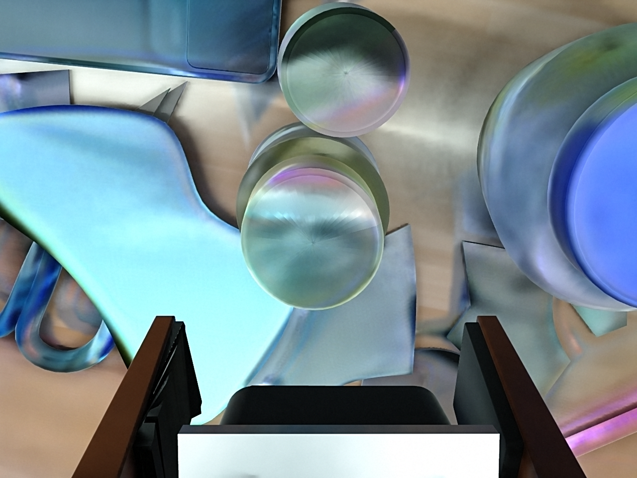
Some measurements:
how much to nudge the hand left or right for the blue handled scissors at pixel (x=32, y=273)
I need it in centimetres. -> 12.9 centimetres to the left
To get the tool pointing straight at pixel (x=147, y=133), which way do I go and by how much? I need it in centimetres. -> 7.2 centimetres to the left and 1.0 centimetres up
Operator check: pixel (x=387, y=286) left or right of TCP? -> right
Robot, how far are your fingertips from pixel (x=204, y=237)? I need it in centimetres. -> 14.0 centimetres
